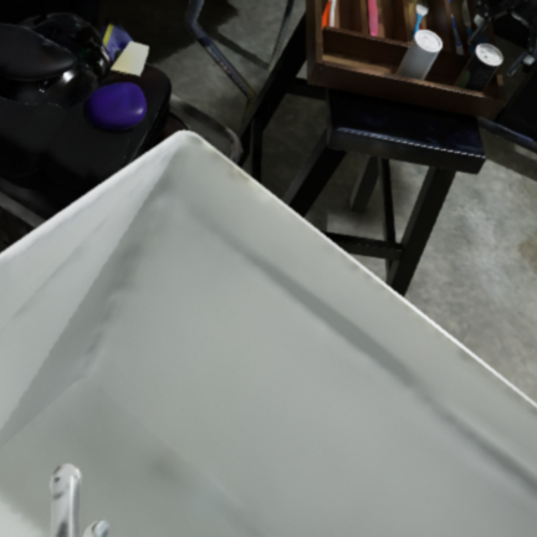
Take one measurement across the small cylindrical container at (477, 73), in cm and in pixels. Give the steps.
Physical span ≈ 7.0 cm
Edge pixels: (468, 89), (494, 46)
Span in the image = √((494 − 468)² + (89 − 46)²) = 50 px
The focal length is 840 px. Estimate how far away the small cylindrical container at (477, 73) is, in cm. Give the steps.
Depth = focal length × physical span / span in the image = 840 × 7.0 / 50 = 117.6 cm
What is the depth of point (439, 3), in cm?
132.6
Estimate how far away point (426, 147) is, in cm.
118.2
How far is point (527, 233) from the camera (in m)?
2.12
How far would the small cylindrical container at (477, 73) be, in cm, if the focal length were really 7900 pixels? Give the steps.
Depth = focal length × physical span / span in the image = 7900 × 7.0 / 50 = 1106.0 cm
